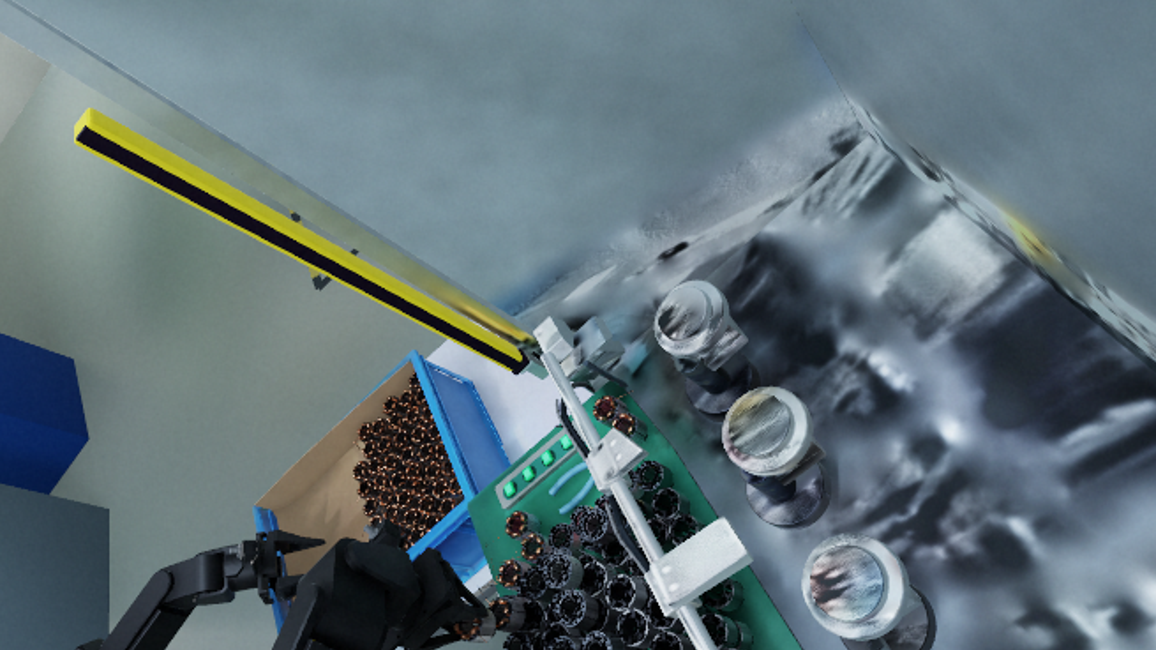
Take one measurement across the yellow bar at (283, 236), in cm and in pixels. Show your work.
Real size ≈ 57.3 cm
Endpoints: (77, 122), (536, 377)
Size in pixels = √((536 − 77)² + (377 − 122)²) = 525 px
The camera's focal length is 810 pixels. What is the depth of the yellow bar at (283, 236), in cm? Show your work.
Distance = focal length × real size / size in pixels = 810 × 57.3 / 525 = 88.4 cm
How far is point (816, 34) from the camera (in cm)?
83.2
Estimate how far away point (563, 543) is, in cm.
99.2
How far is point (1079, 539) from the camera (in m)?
0.712
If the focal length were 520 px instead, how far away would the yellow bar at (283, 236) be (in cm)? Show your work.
Distance = focal length × real size / size in pixels = 520 × 57.3 / 525 = 56.8 cm
